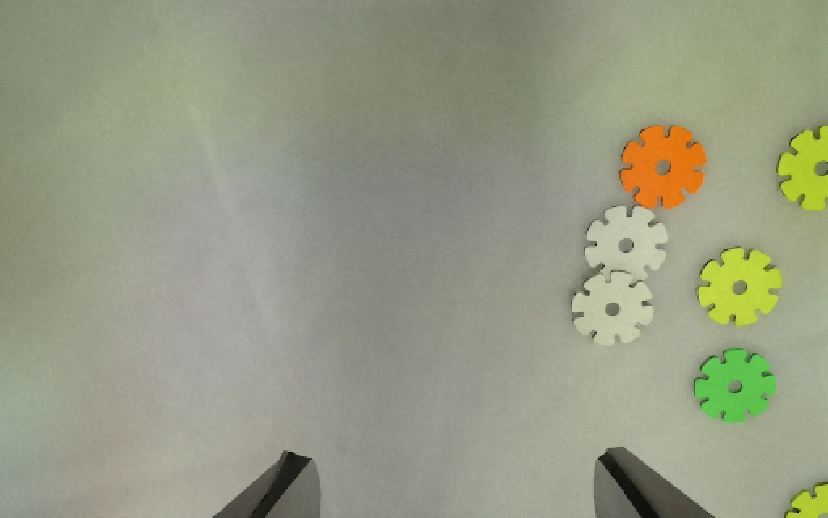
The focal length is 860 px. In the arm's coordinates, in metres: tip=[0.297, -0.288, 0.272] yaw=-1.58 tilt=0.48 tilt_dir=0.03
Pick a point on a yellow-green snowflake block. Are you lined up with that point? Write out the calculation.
Yellow-green snowflake block: at (801, 159)
Where the gripper would land: (454, 192)
Offset right in the image ≈ 0.130 m
Offset up in the image ≈ 0.008 m
Image right, in the arm's axes = (cos(yaw), sin(yaw)) = (cos(-1.58), sin(-1.58)) = (-0.009, -1.000)
Image up, in the arm's axes = (-sin(yaw), cos(yaw)) = (1.000, -0.009)
Move = offset right × image right + offset up × image up = 0.130 × (-0.009, -1.000) + 0.008 × (1.000, -0.009) = (0.007, -0.130) m
Target = tip + move = (0.297, -0.288) + (0.007, -0.130) = (0.304, -0.418) m
Distance to move = √(0.007² + (-0.130)²) = 0.130 m
Lined up (within 0.02 m)? 0.130 ≥ 0.02, so no
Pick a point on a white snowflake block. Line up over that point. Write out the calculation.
White snowflake block: at (610, 256)
Where the gripper would land: (454, 192)
Offset right in the image ≈ 0.060 m
Offset up in the image ≈ -0.027 m
Image right, in the arm's axes = (cos(yaw), sin(yaw)) = (cos(-1.58), sin(-1.58)) = (-0.009, -1.000)
Image up, in the arm's axes = (-sin(yaw), cos(yaw)) = (1.000, -0.009)
Move = offset right × image right + offset up × image up = 0.060 × (-0.009, -1.000) + (-0.027) × (1.000, -0.009) = (-0.028, -0.060) m
Target = tip + move = (0.297, -0.288) + (-0.028, -0.060) = (0.269, -0.348) m
Distance to move = √((-0.028)² + (-0.060)²) = 0.066 m
Lined up before the move (within 0.02 m)? 0.066 ≥ 0.02, so no
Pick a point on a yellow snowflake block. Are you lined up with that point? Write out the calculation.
Yellow snowflake block: at (722, 308)
Where the gripper would land: (454, 192)
Offset right in the image ≈ 0.104 m
Offset up in the image ≈ -0.049 m
Image right, in the arm's axes = (cos(yaw), sin(yaw)) = (cos(-1.58), sin(-1.58)) = (-0.009, -1.000)
Image up, in the arm's axes = (-sin(yaw), cos(yaw)) = (1.000, -0.009)
Move = offset right × image right + offset up × image up = 0.104 × (-0.009, -1.000) + (-0.049) × (1.000, -0.009) = (-0.050, -0.104) m
Target = tip + move = (0.297, -0.288) + (-0.050, -0.104) = (0.247, -0.392) m
Distance to move = √((-0.050)² + (-0.104)²) = 0.115 m
Lined up (within 0.02 m)? 0.115 ≥ 0.02, so no
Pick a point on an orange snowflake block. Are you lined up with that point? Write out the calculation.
Orange snowflake block: at (650, 178)
Where the gripper would land: (454, 192)
Offset right in the image ≈ 0.075 m
Offset up in the image ≈ 0.003 m
Image right, in the arm's axes = (cos(yaw), sin(yaw)) = (cos(-1.58), sin(-1.58)) = (-0.009, -1.000)
Image up, in the arm's axes = (-sin(yaw), cos(yaw)) = (1.000, -0.009)
Move = offset right × image right + offset up × image up = 0.075 × (-0.009, -1.000) + 0.003 × (1.000, -0.009) = (0.002, -0.075) m
Target = tip + move = (0.297, -0.288) + (0.002, -0.075) = (0.299, -0.363) m
Distance to move = √(0.002² + (-0.075)²) = 0.075 m
Lined up (within 0.02 m)? 0.075 ≥ 0.02, so no
